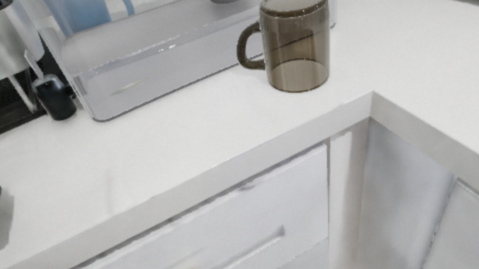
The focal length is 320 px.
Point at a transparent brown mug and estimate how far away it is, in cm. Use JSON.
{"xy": [301, 22], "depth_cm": 29.8}
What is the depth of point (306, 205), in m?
0.41
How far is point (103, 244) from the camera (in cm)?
27.5
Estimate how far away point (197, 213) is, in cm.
32.7
